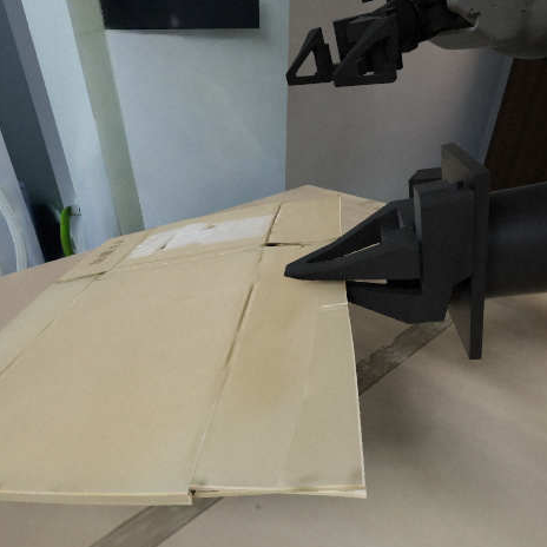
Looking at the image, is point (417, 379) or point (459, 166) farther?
point (417, 379)

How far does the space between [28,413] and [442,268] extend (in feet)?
0.700

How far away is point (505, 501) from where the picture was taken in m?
0.240

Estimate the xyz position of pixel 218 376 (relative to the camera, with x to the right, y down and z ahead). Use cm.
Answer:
(-2.4, 4.5, 16.3)

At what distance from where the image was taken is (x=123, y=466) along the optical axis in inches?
5.11

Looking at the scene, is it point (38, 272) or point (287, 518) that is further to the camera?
point (38, 272)

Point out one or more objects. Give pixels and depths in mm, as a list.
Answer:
- flat carton (259,382): 157 mm

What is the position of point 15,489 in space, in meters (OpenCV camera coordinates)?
(-0.097, 0.081, 0.129)

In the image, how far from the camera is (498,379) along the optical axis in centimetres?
33.7

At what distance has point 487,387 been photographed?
32.8cm

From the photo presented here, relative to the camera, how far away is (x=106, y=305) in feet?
0.839

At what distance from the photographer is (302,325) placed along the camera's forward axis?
7.61 inches

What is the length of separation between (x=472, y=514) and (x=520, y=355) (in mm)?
181

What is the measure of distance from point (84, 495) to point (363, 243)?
19.9 cm

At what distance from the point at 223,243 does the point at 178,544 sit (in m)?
0.214

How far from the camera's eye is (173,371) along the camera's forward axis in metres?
0.174

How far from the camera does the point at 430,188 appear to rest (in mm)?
194

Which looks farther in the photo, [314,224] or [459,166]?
[314,224]
